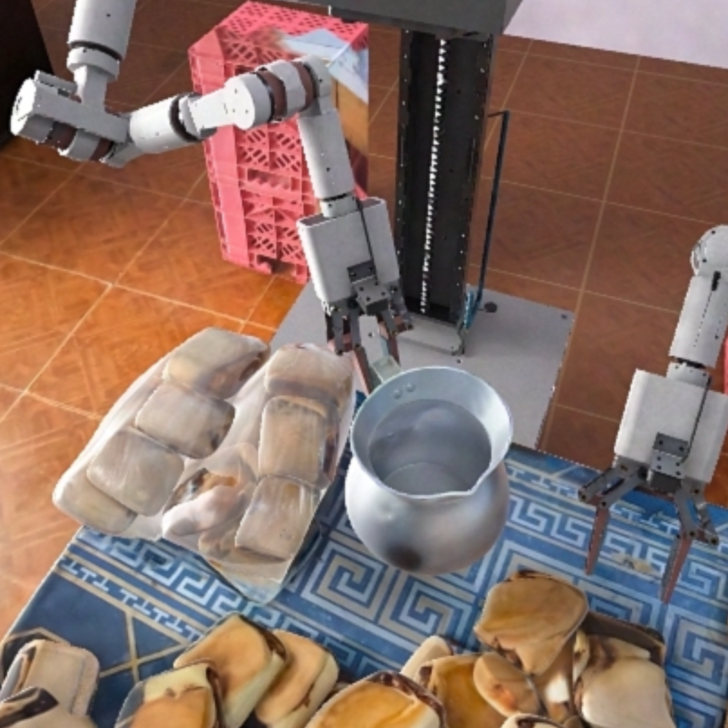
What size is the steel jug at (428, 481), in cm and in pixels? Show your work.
Actual size ≈ 20.4 cm
Endpoints: (419, 574), (440, 366)
Size in the image = √((440 − 419)² + (574 − 366)²) = 209 px
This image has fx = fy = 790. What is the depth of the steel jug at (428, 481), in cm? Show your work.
Depth = focal length × actual size / size in the image = 790 × 20.4 / 209 = 77.1 cm
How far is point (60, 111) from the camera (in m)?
0.883
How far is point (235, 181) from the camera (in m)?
2.113
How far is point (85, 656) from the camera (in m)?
0.804
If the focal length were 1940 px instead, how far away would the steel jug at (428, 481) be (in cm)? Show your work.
Depth = focal length × actual size / size in the image = 1940 × 20.4 / 209 = 189.4 cm
